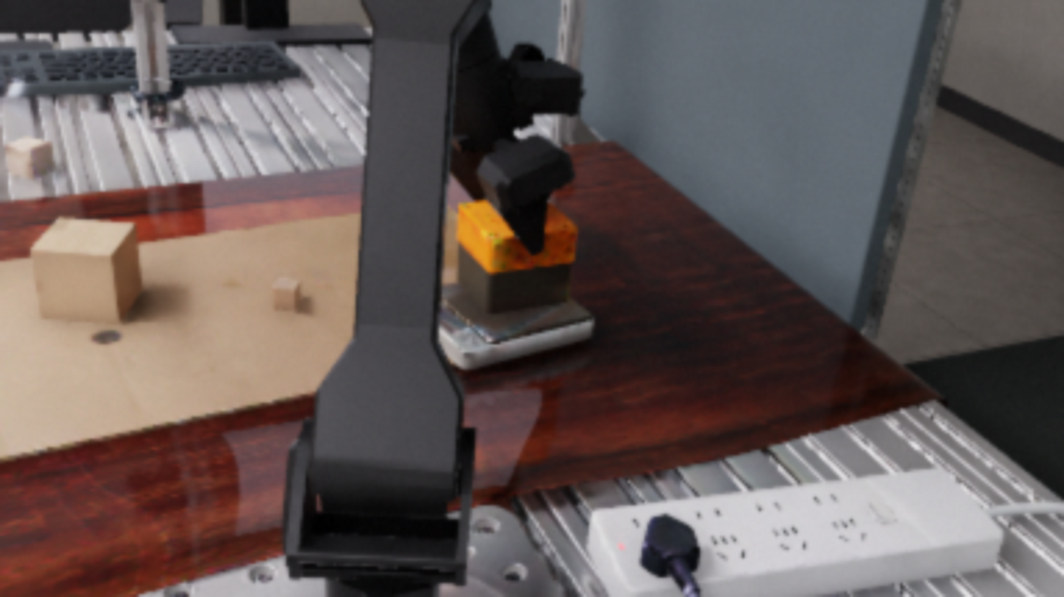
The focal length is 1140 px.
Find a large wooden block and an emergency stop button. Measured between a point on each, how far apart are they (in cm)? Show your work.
Large wooden block: pixel (79, 279), depth ≈ 87.1 cm
Emergency stop button: pixel (520, 276), depth ≈ 92.0 cm
Gap across the image ≈ 33.2 cm
Depth gap = 92.0 - 87.1 = 4.9 cm
Total distance = sqrt(gap across the image^2 + depth gap^2) = sqrt(33.2^2 + 4.9^2) = 33.6 cm
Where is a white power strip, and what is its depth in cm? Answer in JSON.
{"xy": [843, 556], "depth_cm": 70.1}
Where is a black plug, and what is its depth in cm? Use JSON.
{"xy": [679, 540], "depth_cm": 66.9}
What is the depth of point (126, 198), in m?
1.103
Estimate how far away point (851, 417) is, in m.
0.897
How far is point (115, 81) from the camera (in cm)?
134.1
